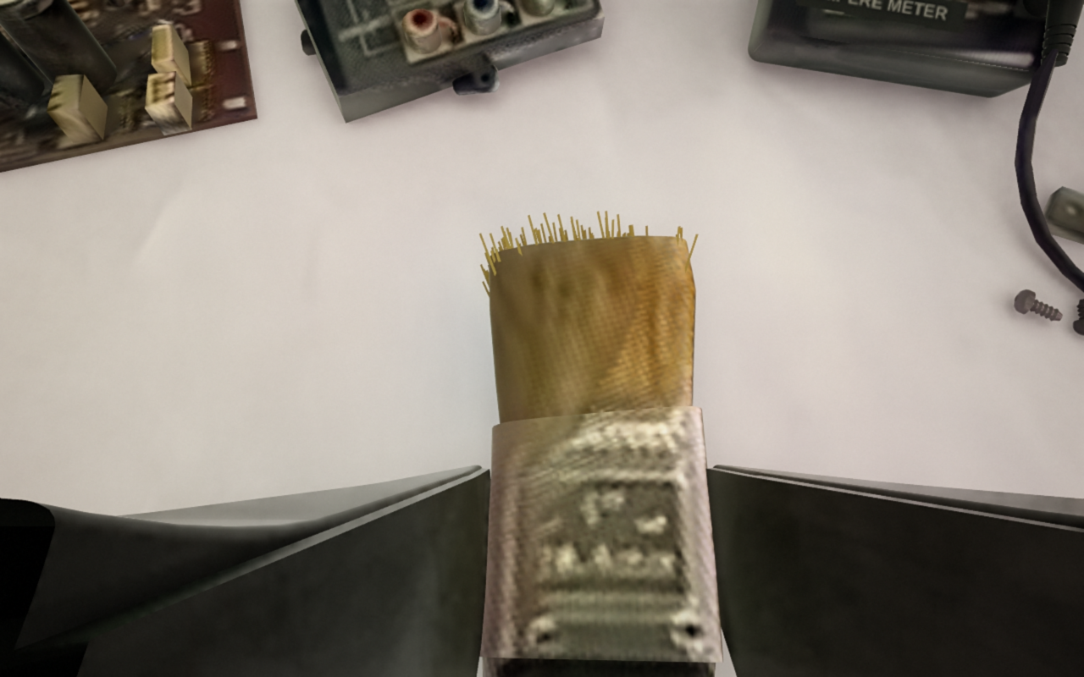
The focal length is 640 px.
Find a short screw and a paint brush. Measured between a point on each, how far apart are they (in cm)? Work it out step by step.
Short screw: at (1023, 300), depth ≈ 15.0 cm
Paint brush: at (583, 422), depth ≈ 8.9 cm
Difference across the image ≈ 10.9 cm
Depth difference = 15.0 - 8.9 = 6.1 cm
Distance = sqrt(difference across the image^2 + depth difference^2) = sqrt(10.9^2 + 6.1^2) = 12.5 cm
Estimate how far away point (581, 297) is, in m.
0.10
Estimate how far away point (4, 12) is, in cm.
14.8
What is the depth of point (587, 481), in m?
0.09
